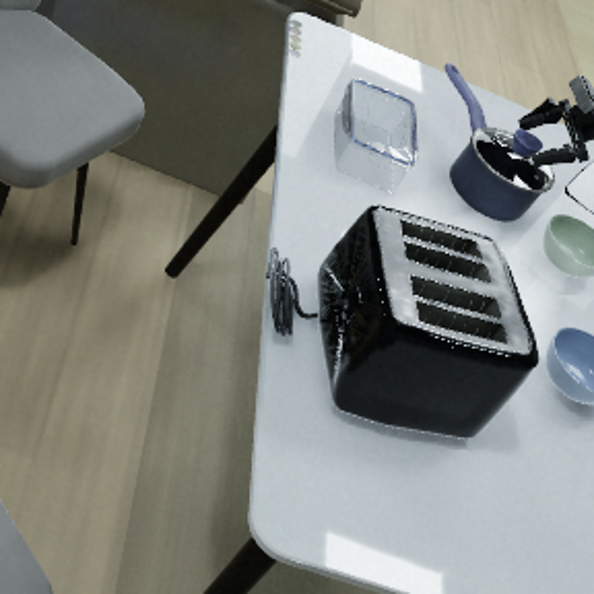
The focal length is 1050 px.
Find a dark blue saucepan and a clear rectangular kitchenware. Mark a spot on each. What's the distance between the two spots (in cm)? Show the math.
Dark blue saucepan: pixel (481, 199), depth: about 184.6 cm
Clear rectangular kitchenware: pixel (372, 104), depth: about 183.8 cm
Offset across the image: about 25.5 cm
Depth offset = 184.6 - 183.8 = 0.8 cm
Distance = sqrt(offset across the image^2 + depth offset^2) = sqrt(25.5^2 + 0.8^2) = 25.5 cm
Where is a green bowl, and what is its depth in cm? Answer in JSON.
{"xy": [576, 244], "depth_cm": 188.9}
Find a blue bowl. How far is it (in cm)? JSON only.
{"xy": [588, 372], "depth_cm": 165.6}
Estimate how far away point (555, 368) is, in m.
1.578
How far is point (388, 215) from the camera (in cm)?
145.8
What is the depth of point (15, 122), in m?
1.994
